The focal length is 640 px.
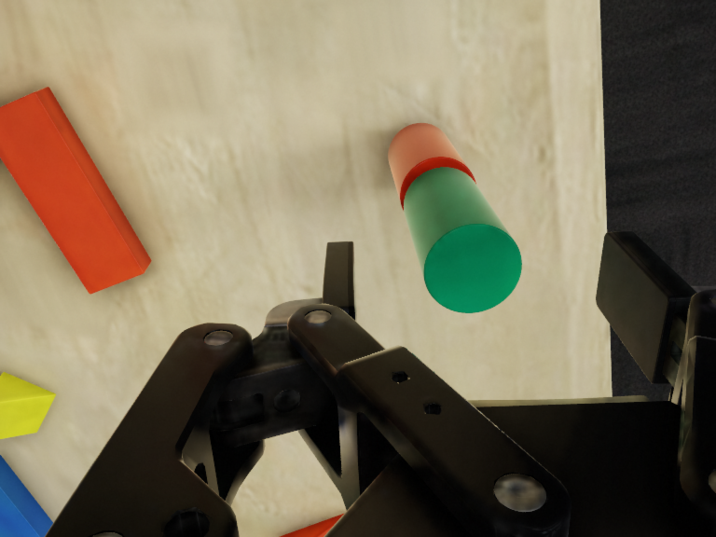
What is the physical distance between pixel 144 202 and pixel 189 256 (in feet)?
0.110

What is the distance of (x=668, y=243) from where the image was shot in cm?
129.2

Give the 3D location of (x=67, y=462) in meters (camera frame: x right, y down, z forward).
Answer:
(-0.166, 0.111, 0.366)

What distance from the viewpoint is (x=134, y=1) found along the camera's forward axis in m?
0.265

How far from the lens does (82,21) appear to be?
268 mm

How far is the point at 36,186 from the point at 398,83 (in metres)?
0.166

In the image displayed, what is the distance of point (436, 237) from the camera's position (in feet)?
0.615

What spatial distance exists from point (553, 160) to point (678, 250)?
1.145 meters

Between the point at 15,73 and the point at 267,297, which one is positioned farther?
the point at 267,297

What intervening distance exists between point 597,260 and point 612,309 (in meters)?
0.173

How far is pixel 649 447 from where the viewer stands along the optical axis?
0.090m

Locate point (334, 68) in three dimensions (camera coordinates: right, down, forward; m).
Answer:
(-0.010, -0.087, 0.279)

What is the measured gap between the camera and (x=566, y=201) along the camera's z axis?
0.309m

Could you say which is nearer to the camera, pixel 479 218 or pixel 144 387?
pixel 144 387

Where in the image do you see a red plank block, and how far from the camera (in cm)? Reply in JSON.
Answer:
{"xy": [70, 180], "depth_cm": 28.0}

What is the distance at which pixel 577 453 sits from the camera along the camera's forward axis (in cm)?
8.9

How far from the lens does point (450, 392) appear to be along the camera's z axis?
0.092 m

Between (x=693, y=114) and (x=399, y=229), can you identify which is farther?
(x=693, y=114)
